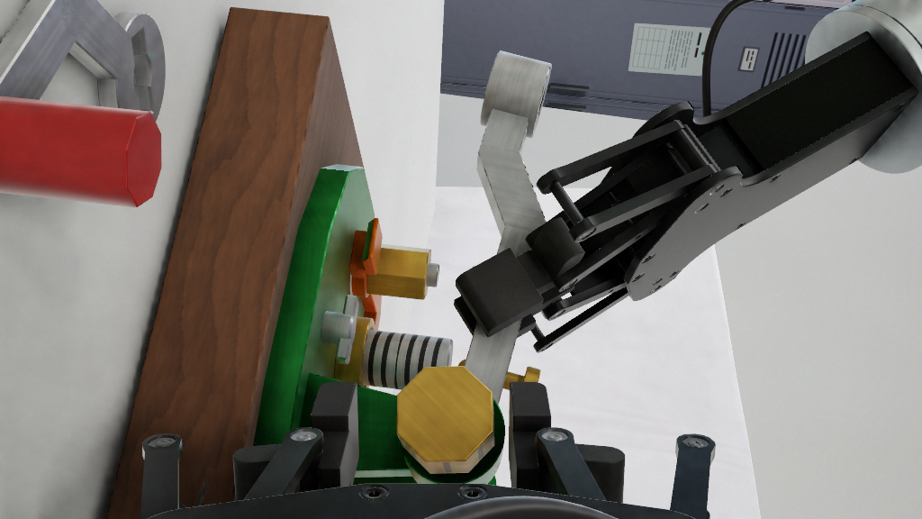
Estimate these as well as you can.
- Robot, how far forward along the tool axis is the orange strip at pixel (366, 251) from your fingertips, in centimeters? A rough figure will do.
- About 6 cm.
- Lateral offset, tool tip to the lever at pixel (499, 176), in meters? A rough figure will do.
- 0.02 m right.
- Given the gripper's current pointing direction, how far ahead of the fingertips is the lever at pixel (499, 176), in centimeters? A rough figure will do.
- The lever at pixel (499, 176) is 9 cm ahead.
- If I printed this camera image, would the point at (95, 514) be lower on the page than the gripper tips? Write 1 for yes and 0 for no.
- 1.
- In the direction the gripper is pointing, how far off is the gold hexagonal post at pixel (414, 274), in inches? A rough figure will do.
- Approximately 3 in.
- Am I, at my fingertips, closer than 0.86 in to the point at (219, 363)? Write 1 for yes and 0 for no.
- 0
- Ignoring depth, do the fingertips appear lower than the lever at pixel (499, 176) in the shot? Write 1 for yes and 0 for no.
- 1.
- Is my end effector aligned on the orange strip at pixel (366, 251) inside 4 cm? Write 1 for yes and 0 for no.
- 1
